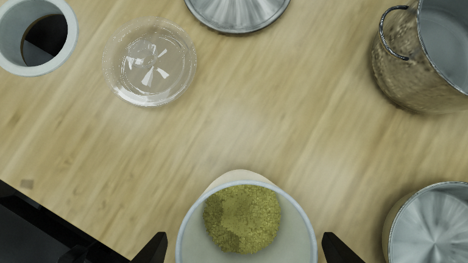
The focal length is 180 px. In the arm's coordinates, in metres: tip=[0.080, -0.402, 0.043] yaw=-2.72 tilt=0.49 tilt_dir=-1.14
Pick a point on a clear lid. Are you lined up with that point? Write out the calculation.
Clear lid: at (136, 59)
Going straight down, the gripper lands at: (241, 209)
Offset right in the picture ≈ -0.092 m
Offset up in the picture ≈ 0.128 m
Picture right, in the arm's axes = (cos(yaw), sin(yaw)) = (cos(-2.72), sin(-2.72)) = (-0.912, -0.409)
Picture up, in the arm's axes = (-sin(yaw), cos(yaw)) = (0.409, -0.912)
Move = offset right * picture right + offset up * picture up = -0.092 * (-0.912, -0.409) + 0.128 * (0.409, -0.912) = (0.136, -0.079) m
Goal = tip + move = (0.080, -0.402) + (0.136, -0.079) = (0.216, -0.481) m
Length of the move = sqrt(0.136^2 + (-0.079)^2) = 0.157 m
Lined up (within 0.02 m)? 0.157 >= 0.02, so no
